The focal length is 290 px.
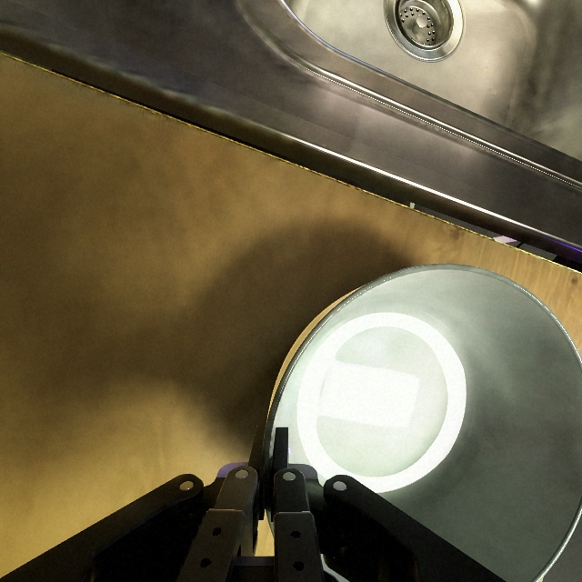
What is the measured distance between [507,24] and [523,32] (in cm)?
2.7

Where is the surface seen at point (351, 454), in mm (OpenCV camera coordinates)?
(40, 109, 196)

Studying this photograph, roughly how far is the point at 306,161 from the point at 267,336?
0.436ft

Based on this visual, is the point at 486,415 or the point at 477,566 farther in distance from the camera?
the point at 486,415

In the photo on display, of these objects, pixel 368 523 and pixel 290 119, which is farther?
pixel 290 119

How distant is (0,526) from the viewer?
0.165 meters

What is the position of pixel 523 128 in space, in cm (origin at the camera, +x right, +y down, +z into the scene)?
(32.2, -22.5, 40.6)

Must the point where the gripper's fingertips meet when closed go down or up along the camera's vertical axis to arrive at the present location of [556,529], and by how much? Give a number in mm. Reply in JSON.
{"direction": "down", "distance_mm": 45}

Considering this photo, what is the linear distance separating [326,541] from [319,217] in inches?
6.62

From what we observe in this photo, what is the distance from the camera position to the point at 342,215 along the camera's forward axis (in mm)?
202

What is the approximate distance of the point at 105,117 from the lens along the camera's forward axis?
0.171 meters

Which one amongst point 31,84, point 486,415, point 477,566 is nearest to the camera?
point 477,566

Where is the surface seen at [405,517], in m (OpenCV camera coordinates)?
(0.035, 0.070, 0.090)

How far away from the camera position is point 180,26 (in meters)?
0.182

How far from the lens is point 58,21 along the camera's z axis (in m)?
0.169

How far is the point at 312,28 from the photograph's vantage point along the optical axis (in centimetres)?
35.1

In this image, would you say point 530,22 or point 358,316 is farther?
point 530,22

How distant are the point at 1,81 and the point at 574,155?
53.3 centimetres

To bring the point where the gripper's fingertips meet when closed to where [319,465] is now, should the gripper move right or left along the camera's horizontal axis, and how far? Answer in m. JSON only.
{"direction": "right", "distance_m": 0.028}

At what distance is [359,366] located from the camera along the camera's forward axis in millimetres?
195

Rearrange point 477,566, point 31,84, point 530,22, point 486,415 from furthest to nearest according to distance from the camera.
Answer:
point 530,22 → point 486,415 → point 31,84 → point 477,566

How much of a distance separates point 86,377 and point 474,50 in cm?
57.7

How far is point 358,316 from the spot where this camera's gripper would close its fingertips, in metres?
0.093

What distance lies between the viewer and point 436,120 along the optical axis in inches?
8.55

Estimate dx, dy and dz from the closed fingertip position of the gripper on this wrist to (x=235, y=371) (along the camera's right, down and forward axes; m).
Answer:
(-0.027, -0.029, 0.035)

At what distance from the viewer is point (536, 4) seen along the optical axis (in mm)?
406

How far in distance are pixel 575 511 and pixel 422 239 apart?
17.4 centimetres
